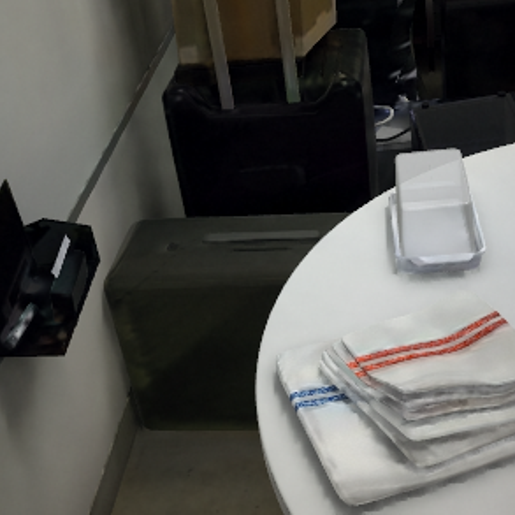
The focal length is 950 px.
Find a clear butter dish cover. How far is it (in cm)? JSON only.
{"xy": [424, 208], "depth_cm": 101.4}
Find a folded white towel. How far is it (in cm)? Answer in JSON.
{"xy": [350, 470], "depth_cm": 79.0}
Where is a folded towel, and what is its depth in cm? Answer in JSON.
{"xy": [436, 355], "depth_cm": 86.5}
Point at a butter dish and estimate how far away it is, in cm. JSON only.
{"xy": [413, 262], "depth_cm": 103.2}
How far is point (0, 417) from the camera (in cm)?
135.0
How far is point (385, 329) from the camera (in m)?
0.906
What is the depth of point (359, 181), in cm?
187.8
